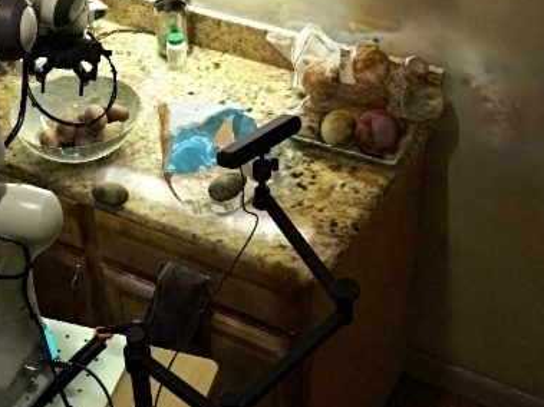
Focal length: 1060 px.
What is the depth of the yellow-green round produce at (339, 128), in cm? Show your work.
Real size ~ 8.0 cm
Edge pixels: (339, 110), (339, 147)
Size in pixels = 147 - 110 = 37 px
Depth = focal length * real size / size in pixels = 1060 * 8.0 / 37 = 229.2 cm
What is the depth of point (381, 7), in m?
2.406
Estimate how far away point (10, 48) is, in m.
1.560
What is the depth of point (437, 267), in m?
2.727
